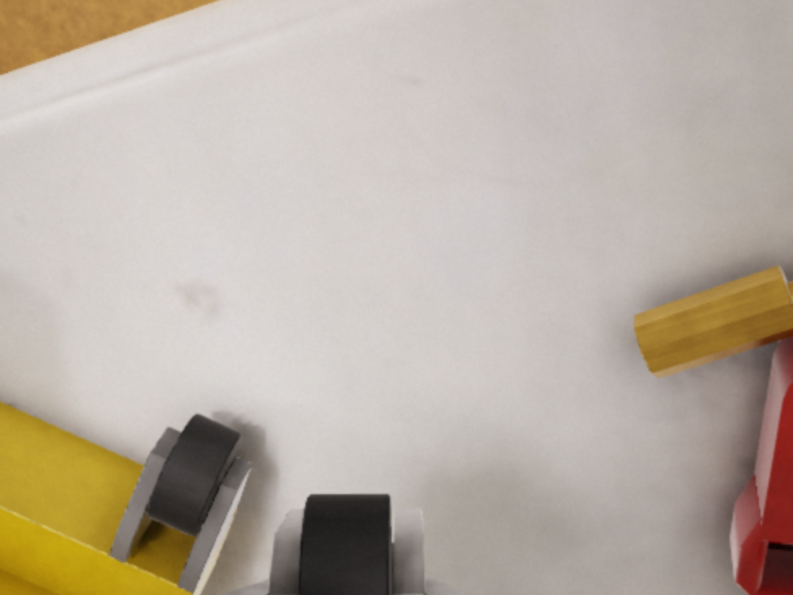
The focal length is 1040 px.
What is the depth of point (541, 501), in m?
0.228
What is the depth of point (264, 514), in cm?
24.7
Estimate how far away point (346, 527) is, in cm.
13.0
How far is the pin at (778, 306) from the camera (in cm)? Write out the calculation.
True size ≈ 1.3 cm
Endpoints: (766, 269), (789, 337)
Size in the image = √((789 - 766)² + (337 - 269)²) = 72 px
Distance = focal length × true size / size in the image = 1040 × 1.3 / 72 = 18.8 cm
